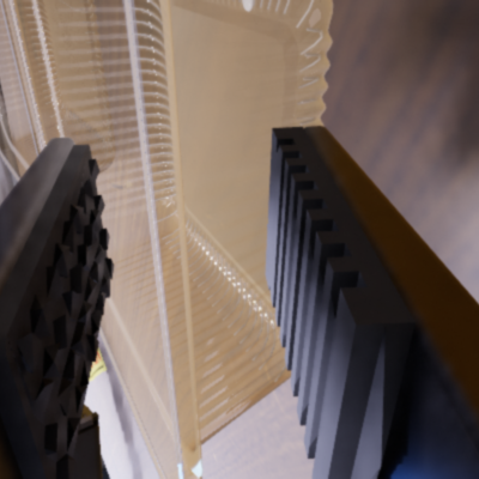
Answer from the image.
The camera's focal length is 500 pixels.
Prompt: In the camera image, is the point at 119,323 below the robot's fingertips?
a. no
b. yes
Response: b

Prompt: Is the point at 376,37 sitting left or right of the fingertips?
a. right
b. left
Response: a

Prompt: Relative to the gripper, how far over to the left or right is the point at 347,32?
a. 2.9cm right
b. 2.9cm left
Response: a

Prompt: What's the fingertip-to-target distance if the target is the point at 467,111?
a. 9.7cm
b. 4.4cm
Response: b

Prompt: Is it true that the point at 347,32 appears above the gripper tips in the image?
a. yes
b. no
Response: a

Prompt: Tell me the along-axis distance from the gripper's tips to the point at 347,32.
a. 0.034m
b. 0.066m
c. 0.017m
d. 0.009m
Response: a

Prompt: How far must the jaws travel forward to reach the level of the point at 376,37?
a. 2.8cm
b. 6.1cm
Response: a

